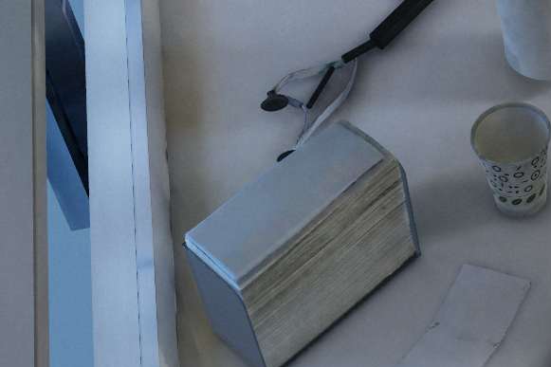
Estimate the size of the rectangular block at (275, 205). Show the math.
Actual size ≈ 20.9 cm
Opposite edges: (210, 258), (361, 138)
Size in pixels = √((361 - 210)² + (258 - 138)²) = 193 px
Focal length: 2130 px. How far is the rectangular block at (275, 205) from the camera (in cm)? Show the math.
Depth = focal length · actual size / size in pixels = 2130 · 20.9 / 193 = 230.7 cm
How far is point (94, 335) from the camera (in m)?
2.259
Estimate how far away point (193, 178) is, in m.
2.500
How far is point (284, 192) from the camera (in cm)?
222.2
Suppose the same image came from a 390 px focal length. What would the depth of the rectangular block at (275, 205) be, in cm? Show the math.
Depth = focal length · actual size / size in pixels = 390 · 20.9 / 193 = 42.2 cm
